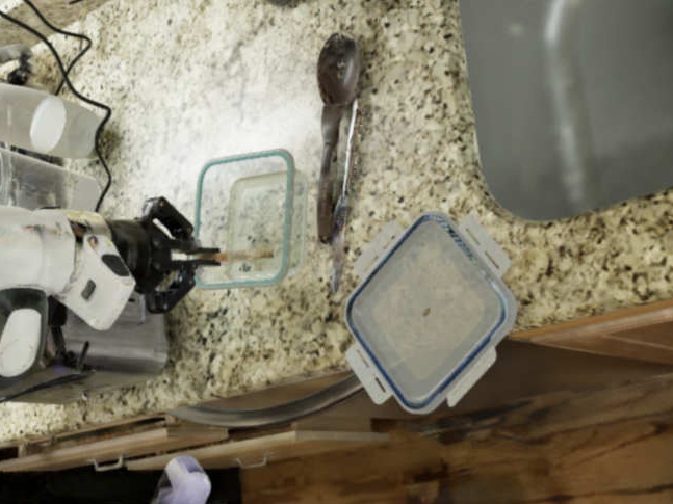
- Quick one: depth of the container lid located at (383, 338), in m? Digits only.
= 1.15
- Guess how far the spot at pixel (268, 77) is from the lens. Use m. Digits only.
= 1.34
- Find the real distance, not the image one, between the container lid located at (383, 338) and the dark brown utensil located at (341, 67). Use m. Digits only.
= 0.34
- Camera-to-dark brown utensil located at (341, 67) range, in m? Digits only.
= 1.25
- What depth does the camera see the spot at pixel (444, 38) at, in m? Digits only.
= 1.17
- Estimate depth: the spot at pixel (417, 85). Use m. Digits only.
= 1.18
